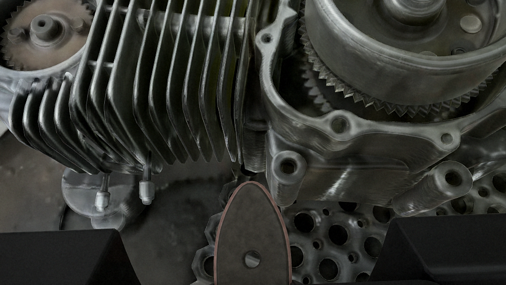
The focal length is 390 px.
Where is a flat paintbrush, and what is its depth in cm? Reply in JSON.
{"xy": [237, 226], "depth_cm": 15.3}
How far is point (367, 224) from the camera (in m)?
0.41
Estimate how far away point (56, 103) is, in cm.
23.6
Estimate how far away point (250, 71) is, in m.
0.25
